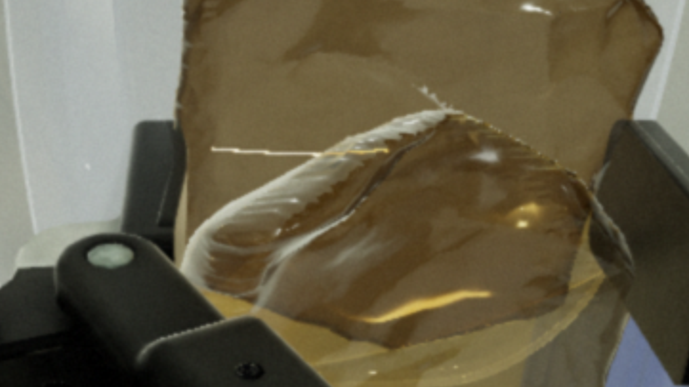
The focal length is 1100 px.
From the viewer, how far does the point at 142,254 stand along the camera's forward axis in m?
0.12

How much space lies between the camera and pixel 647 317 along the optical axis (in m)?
0.15

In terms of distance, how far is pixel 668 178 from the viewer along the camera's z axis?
146mm

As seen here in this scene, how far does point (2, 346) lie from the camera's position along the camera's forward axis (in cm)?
10.8

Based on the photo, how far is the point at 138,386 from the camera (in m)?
0.10
